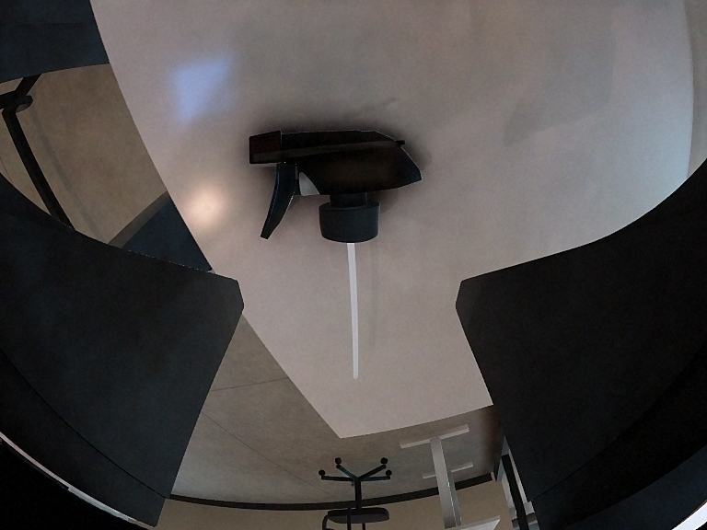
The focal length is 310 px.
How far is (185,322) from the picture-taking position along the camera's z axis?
0.066m

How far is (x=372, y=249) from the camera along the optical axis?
0.644 ft

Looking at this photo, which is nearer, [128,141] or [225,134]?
[225,134]

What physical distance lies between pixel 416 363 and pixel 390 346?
0.037m

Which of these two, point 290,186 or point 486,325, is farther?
point 290,186

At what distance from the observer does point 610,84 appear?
129 mm

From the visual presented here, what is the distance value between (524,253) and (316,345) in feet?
0.575

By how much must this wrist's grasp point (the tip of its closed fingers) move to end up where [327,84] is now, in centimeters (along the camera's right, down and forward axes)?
(-1.2, -10.1, 3.7)

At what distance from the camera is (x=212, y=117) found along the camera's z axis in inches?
5.69

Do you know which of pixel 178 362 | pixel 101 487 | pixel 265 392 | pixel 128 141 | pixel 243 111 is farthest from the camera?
pixel 265 392

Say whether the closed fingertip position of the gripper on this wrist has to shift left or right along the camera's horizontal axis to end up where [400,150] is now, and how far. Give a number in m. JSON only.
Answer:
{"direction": "right", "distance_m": 0.025}

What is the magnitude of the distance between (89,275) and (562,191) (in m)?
0.234

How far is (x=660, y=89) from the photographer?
0.123m

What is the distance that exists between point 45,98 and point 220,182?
4.245 feet

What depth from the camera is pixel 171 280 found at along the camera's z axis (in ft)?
0.198

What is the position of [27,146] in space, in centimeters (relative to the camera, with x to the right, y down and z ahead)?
(-118.9, -43.1, 62.6)

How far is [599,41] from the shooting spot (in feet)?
0.374

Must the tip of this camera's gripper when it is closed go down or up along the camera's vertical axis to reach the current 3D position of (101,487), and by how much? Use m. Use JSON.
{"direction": "down", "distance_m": 0.029}

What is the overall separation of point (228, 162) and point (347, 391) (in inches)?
9.04

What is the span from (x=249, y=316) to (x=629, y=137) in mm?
315

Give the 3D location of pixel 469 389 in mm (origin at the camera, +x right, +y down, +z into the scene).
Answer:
(122, 132, 298)

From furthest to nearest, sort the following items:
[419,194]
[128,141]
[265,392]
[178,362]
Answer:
[265,392] > [128,141] > [419,194] > [178,362]

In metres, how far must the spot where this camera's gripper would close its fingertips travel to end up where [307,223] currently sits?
0.092

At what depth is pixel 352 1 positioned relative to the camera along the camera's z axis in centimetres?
11.4

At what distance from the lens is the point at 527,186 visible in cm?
17.3

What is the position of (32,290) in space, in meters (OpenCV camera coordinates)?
(-0.041, 0.003, 0.025)

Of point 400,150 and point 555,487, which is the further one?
point 400,150
